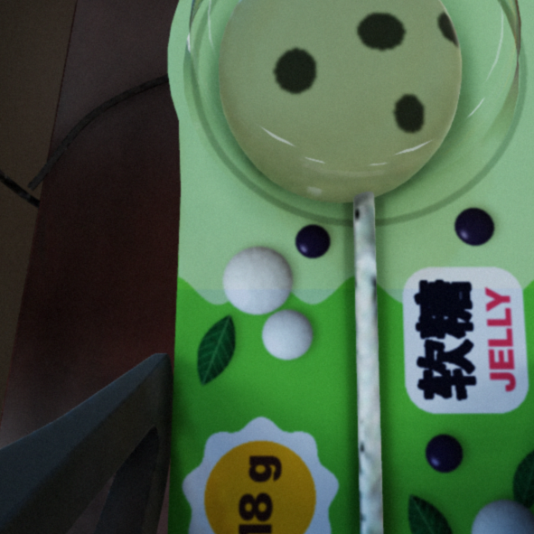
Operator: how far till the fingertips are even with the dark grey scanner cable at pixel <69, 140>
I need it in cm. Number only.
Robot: 20.5
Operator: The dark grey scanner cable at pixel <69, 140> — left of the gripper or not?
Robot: yes
